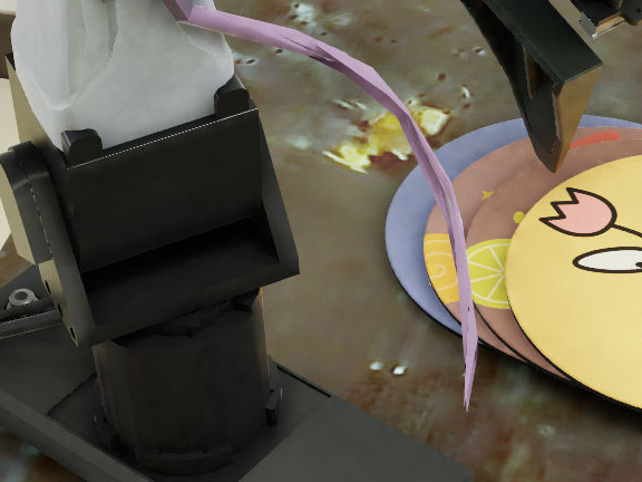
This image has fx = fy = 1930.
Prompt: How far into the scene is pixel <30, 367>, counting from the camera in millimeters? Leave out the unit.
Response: 735

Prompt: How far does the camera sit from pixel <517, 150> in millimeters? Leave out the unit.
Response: 855

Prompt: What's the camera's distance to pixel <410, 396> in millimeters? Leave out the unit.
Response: 754

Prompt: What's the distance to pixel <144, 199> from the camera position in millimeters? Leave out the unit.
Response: 632

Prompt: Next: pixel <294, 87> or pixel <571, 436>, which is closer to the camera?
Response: pixel <571, 436>

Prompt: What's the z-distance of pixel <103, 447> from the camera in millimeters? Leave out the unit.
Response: 703

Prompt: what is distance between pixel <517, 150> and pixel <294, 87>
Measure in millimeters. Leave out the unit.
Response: 118

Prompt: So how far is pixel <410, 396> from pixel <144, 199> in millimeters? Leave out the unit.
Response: 171

